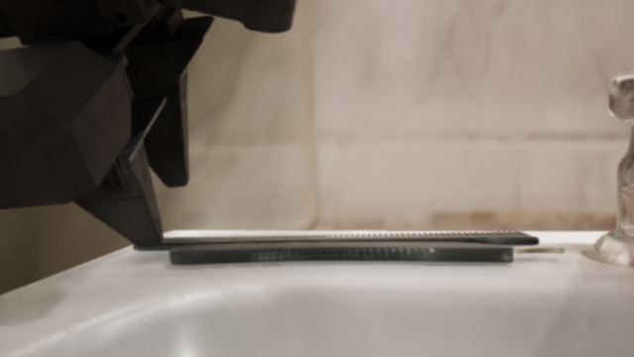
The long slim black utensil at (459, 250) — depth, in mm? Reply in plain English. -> I'd say 208 mm.
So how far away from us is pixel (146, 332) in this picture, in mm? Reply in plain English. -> Maybe 176 mm.
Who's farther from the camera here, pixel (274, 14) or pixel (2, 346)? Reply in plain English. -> That's pixel (274, 14).
